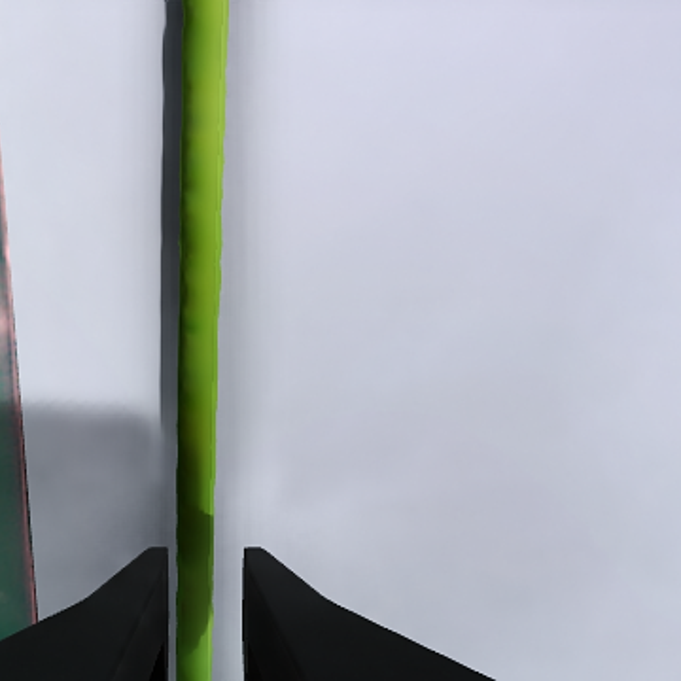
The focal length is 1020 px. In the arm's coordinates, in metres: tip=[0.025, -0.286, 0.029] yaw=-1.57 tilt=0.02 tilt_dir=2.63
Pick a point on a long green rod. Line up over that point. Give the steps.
Long green rod: pixel (190, 615)
Where the gripper would land: (206, 555)
Offset right in the image: about -0.003 m
Offset up in the image: about -0.011 m
Image right, in the arm's axes = (cos(yaw), sin(yaw)) = (cos(-1.57), sin(-1.57)) = (0.001, -1.000)
Image up, in the arm's axes = (-sin(yaw), cos(yaw)) = (1.000, 0.001)
Move = offset right * image right + offset up * image up = -0.003 * (0.001, -1.000) + (-0.011) * (1.000, 0.001) = (-0.011, 0.003) m
Target = tip + move = (0.025, -0.286) + (-0.011, 0.003) = (0.014, -0.283) m
Distance to move = sqrt((-0.011)^2 + 0.003^2) = 0.011 m
Lined up to begin with (within 0.02 m)? 0.011 < 0.02, so yes
